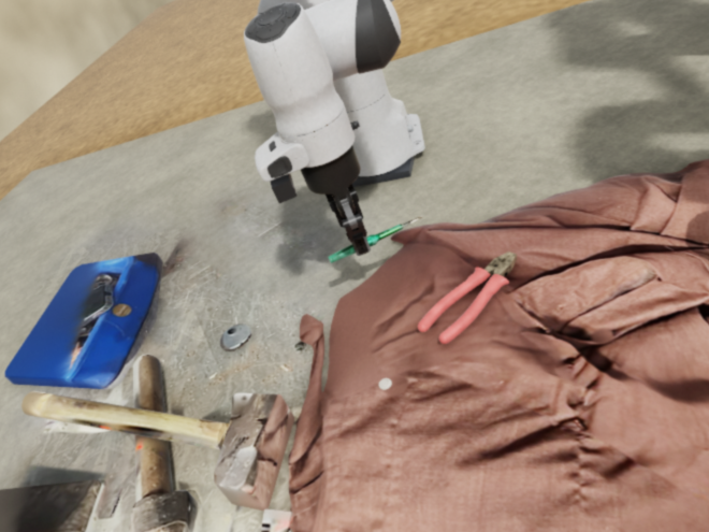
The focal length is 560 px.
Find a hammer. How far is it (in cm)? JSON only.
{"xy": [270, 431], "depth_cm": 68.8}
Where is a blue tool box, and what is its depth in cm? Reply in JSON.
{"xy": [66, 350], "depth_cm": 108.5}
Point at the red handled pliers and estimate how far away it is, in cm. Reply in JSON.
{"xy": [494, 267], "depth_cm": 72.5}
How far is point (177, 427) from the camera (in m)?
0.729
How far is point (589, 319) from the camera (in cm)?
61.7
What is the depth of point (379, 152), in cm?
109.1
